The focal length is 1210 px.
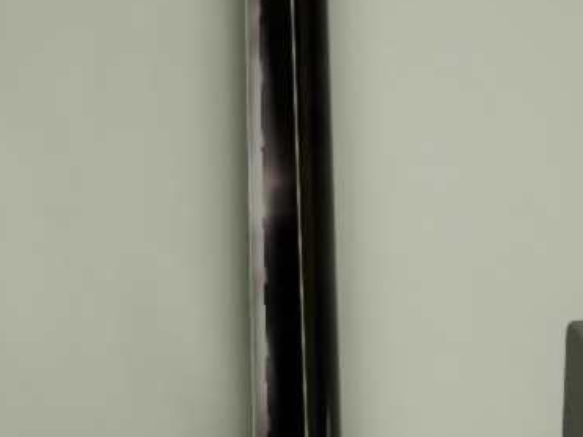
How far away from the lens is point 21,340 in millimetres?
156

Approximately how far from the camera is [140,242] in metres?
0.159

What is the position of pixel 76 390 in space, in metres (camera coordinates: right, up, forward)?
(-0.028, -0.022, 0.155)

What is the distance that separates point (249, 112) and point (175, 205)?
0.053ft

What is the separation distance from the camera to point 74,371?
0.155 metres

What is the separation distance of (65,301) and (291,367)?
3.2 cm

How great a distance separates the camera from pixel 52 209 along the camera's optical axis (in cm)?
15.9

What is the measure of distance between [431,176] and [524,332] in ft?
0.078

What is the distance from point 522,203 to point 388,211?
18 millimetres

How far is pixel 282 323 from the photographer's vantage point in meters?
0.146

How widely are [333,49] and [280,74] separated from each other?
0.015 m

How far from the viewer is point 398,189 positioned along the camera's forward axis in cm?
16.2

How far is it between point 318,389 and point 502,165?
41 millimetres

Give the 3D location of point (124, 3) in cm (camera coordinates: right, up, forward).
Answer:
(-2.3, 2.9, 16.4)

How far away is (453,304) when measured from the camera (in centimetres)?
15.9

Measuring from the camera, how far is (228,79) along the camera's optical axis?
0.163 m

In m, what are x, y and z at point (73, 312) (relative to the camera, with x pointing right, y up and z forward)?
(-0.028, -0.012, 0.157)

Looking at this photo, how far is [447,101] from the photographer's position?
164 millimetres
